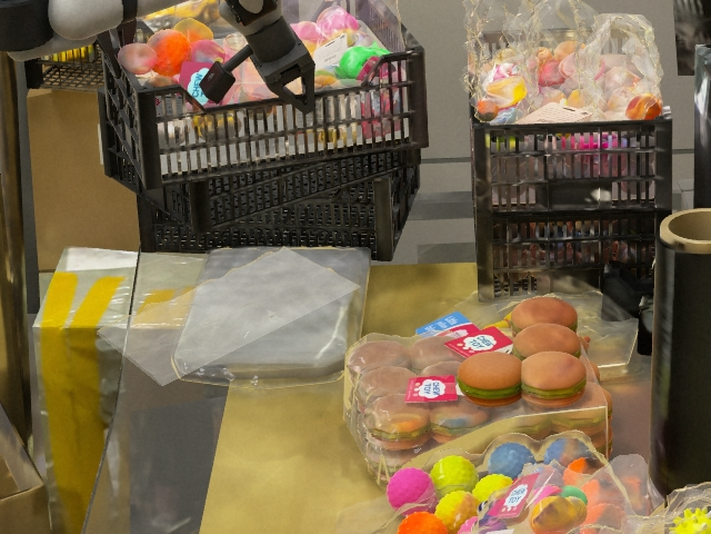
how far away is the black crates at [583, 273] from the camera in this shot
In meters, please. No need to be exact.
3.9 m
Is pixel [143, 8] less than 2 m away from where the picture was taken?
no
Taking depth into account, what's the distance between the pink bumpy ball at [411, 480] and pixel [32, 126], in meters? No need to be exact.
1.6 m
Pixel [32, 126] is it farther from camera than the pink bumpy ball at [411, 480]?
yes
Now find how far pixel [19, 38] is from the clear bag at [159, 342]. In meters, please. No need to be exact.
0.7 m
